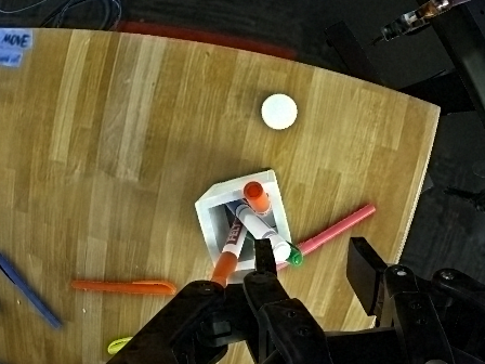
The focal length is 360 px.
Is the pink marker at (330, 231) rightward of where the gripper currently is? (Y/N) Y.
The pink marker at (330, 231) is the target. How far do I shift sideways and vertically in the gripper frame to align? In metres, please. 0.062 metres to the right / 0.064 metres down.
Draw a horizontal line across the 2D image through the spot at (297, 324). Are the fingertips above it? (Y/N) Y.
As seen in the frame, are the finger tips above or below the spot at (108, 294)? Above.
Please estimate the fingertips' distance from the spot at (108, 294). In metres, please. 0.329 metres.
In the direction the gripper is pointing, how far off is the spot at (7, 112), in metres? 0.246 metres.
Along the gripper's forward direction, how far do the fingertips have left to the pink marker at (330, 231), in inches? 7.6 inches.
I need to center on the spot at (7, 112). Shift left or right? Left.
